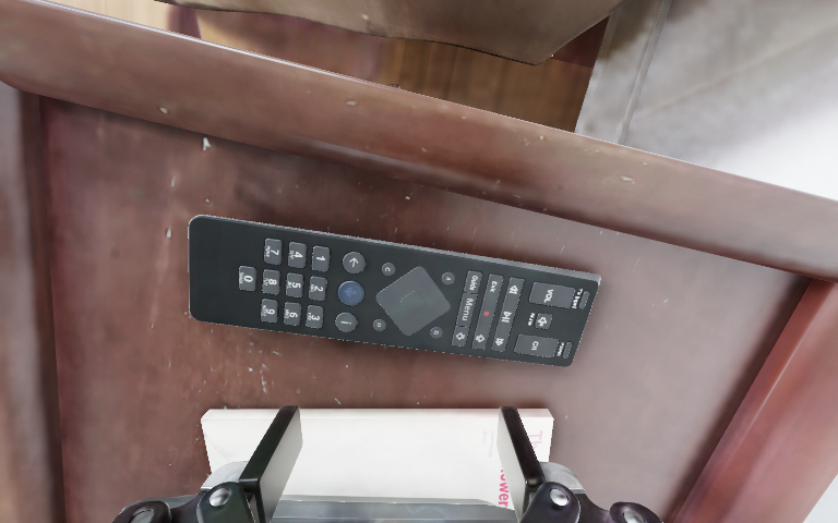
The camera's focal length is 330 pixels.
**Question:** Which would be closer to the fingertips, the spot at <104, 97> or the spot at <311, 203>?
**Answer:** the spot at <311, 203>

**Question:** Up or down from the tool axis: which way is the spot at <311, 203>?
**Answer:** up

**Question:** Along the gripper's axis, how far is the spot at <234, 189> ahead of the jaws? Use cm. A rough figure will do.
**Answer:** 2 cm

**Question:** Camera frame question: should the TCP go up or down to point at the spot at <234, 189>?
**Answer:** up

